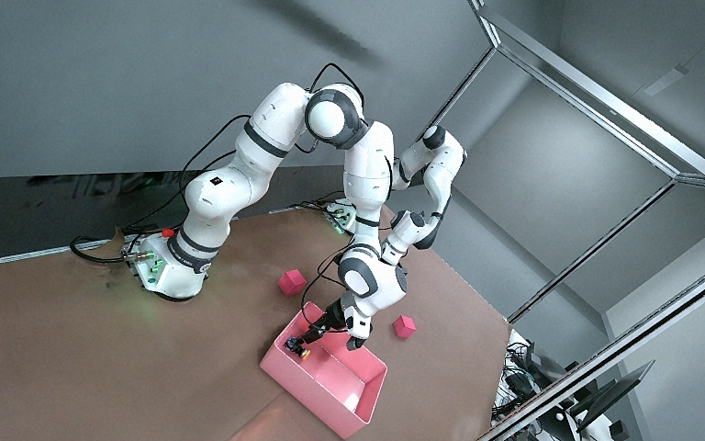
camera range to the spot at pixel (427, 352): 1.58 metres
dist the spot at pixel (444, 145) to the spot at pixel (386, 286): 0.82 metres
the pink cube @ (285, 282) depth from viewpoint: 1.33 metres
